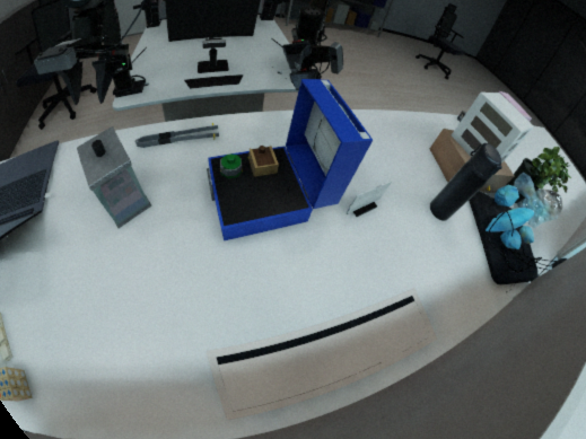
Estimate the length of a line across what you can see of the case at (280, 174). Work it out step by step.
Actual size ~ 29.1 cm
Edge pixels: (220, 225), (353, 113)
Size in pixels = sqrt((353 - 220)**2 + (225 - 113)**2) = 174 px
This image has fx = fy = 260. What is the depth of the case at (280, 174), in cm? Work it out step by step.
Distance = focal length * actual size / size in pixels = 260 * 29.1 / 174 = 43.5 cm
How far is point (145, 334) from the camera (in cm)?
31.4
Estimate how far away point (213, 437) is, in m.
0.248
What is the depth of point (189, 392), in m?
0.283
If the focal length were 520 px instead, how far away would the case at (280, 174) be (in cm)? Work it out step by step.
Distance = focal length * actual size / size in pixels = 520 * 29.1 / 174 = 87.0 cm
